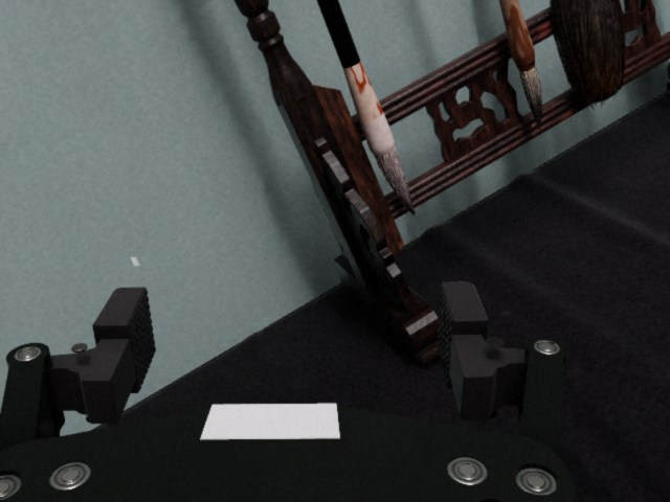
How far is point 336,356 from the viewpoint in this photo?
381 mm

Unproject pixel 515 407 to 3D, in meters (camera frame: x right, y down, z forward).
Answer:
(0.076, 0.066, 0.304)

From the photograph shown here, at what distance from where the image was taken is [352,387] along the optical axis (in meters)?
0.35

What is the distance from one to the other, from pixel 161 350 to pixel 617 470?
257 millimetres

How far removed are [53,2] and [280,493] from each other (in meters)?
0.30

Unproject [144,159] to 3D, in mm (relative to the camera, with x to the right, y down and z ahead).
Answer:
(-99, -48, 377)

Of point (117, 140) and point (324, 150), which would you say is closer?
point (324, 150)

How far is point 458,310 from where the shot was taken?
0.518 ft

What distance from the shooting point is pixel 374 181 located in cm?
35.5

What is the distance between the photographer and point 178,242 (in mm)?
399

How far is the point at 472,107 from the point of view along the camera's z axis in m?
0.36

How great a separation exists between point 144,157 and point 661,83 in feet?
1.11

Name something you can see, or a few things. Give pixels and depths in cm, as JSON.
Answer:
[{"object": "thin brush", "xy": [376, 142], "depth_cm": 33.5}, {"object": "dark brown brush rack", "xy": [365, 267], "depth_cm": 36.5}]

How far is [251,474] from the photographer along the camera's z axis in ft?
0.36

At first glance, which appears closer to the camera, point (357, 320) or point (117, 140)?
point (117, 140)

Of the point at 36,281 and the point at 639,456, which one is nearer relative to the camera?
the point at 639,456

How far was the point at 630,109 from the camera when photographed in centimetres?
48.1

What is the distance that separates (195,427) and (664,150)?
1.252 ft
